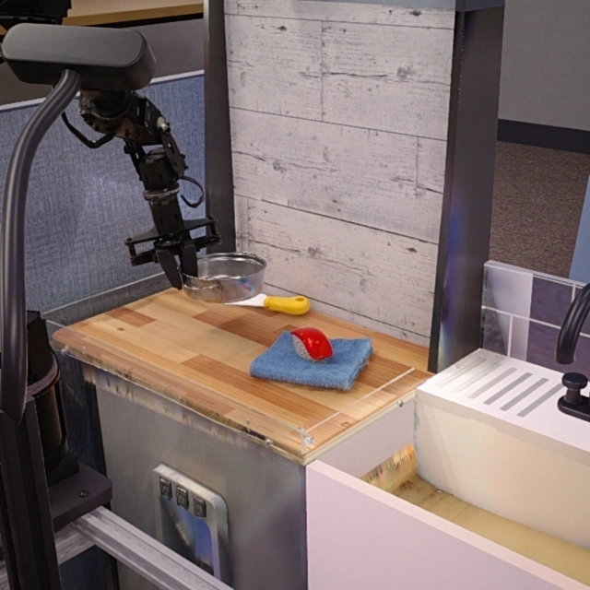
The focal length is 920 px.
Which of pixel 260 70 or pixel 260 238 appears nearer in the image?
pixel 260 70

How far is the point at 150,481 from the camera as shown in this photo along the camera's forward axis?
3.335 feet

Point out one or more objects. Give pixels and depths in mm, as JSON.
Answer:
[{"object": "silver metal pot", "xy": [215, 285], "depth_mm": 960}, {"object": "toy knife", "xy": [296, 308], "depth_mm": 1076}, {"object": "towel", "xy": [283, 357], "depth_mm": 953}]

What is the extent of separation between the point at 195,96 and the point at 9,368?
0.824 m

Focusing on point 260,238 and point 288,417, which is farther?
point 260,238

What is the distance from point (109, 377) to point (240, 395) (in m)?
0.188

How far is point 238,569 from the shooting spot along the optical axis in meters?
0.941

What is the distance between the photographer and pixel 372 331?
3.404 feet

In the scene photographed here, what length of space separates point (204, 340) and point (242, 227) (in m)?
0.180

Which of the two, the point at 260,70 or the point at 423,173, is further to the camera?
the point at 260,70

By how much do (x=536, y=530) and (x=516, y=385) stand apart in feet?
0.457

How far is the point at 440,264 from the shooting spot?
0.901 m

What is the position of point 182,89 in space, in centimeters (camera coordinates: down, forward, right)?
(-26.1, 117.6, -14.4)

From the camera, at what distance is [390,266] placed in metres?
0.998

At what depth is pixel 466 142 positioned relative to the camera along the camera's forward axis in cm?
87.3

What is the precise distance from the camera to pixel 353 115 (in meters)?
0.970

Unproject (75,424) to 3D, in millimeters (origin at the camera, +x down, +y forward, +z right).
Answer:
(160, 1140, -271)

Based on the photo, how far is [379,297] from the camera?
40.20 inches
